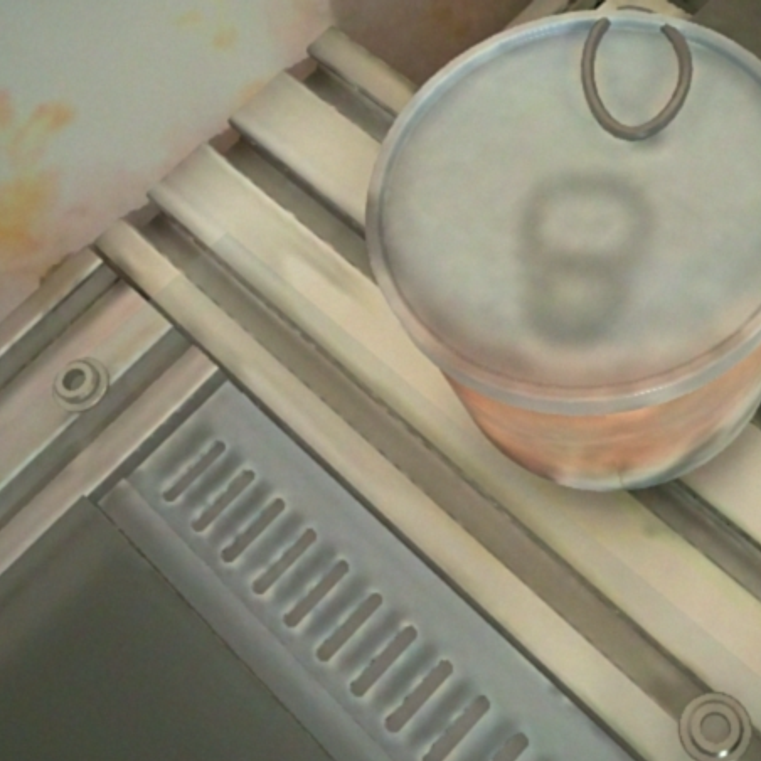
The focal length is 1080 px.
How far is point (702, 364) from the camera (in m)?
0.173
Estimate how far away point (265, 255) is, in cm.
27.7
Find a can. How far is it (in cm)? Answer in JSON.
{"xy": [662, 182], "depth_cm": 19.0}
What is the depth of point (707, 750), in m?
0.208
